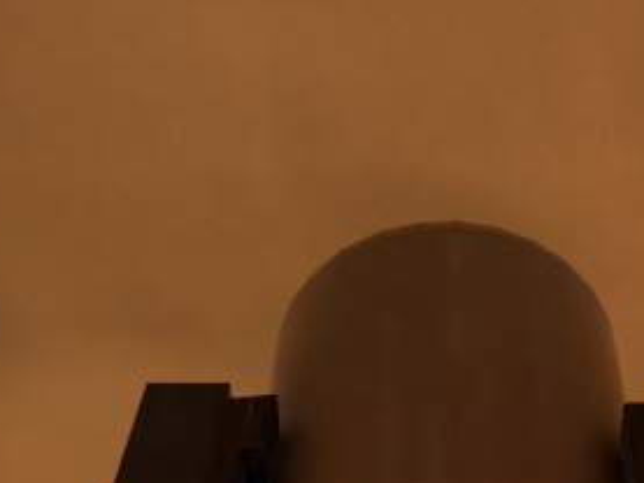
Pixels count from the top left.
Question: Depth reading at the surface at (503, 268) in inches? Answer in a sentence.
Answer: The camera is 4.9 inches from the surface at (503, 268).

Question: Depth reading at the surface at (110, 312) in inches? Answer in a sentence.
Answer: The camera is 5.9 inches from the surface at (110, 312).

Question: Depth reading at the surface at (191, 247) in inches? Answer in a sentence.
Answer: The camera is 5.7 inches from the surface at (191, 247).

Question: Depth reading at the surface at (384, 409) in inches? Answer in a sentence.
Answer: The camera is 4.3 inches from the surface at (384, 409).

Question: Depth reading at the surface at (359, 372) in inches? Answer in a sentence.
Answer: The camera is 4.5 inches from the surface at (359, 372).

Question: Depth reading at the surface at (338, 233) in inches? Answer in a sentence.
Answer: The camera is 5.7 inches from the surface at (338, 233).

